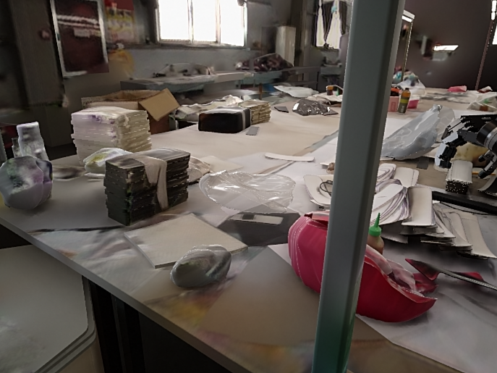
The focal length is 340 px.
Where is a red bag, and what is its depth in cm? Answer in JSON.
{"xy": [398, 303], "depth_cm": 67.5}
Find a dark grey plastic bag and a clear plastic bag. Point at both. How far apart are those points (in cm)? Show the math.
Dark grey plastic bag: pixel (318, 107), depth ≈ 284.2 cm
Clear plastic bag: pixel (251, 199), depth ≈ 111.3 cm
Offset in the image plane ≈ 85.4 cm
Depth offset = 284.2 - 111.3 = 172.9 cm
Distance = √(offset in the image plane² + depth offset²) = √(85.4² + 172.9²) = 192.8 cm
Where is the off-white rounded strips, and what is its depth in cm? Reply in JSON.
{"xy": [423, 211], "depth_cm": 99.3}
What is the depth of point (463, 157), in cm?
160.0
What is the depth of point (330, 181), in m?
1.298
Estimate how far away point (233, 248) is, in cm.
91.7
